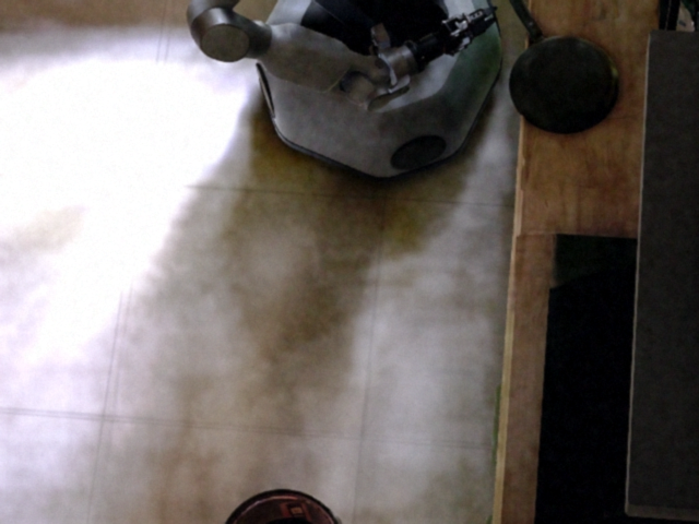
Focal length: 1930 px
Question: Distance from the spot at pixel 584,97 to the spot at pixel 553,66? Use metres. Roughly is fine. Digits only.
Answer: 0.1

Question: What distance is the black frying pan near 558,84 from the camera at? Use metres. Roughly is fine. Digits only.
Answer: 3.8

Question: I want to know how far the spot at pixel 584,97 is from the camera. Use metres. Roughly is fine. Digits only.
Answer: 3.8

